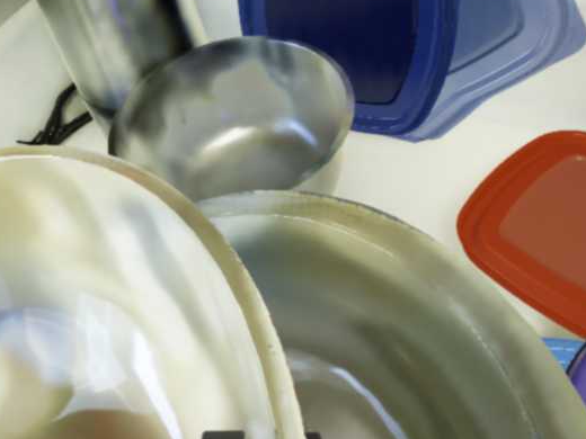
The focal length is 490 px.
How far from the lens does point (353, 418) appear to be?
0.23 metres

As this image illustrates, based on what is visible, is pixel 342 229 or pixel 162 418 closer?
pixel 162 418

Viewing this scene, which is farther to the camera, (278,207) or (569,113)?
(569,113)

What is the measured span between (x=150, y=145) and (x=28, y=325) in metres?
0.24

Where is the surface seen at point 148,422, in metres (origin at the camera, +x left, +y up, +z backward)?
(0.047, -0.065, -0.151)

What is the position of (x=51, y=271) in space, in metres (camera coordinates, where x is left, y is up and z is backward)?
(0.080, -0.017, -0.157)

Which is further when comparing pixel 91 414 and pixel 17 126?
pixel 17 126

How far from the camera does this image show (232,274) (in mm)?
89

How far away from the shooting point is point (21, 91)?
414 millimetres

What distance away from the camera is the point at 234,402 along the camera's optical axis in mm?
124

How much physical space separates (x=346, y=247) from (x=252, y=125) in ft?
0.88

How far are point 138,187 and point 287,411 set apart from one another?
62 mm

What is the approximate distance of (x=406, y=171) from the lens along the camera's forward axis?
0.40 m

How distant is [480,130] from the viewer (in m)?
0.41

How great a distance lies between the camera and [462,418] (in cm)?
15.9

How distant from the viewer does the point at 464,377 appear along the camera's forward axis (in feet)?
0.49

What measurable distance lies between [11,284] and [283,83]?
0.940ft

